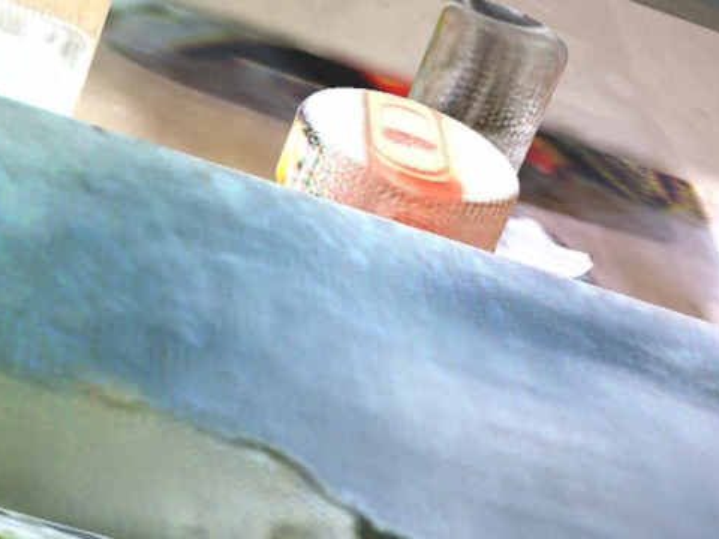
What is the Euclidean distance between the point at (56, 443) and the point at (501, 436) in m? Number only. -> 0.105
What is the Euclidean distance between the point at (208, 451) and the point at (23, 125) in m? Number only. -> 0.122
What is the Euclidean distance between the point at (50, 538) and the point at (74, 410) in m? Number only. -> 0.054
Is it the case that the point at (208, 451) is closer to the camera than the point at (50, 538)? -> no
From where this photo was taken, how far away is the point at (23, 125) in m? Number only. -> 0.382
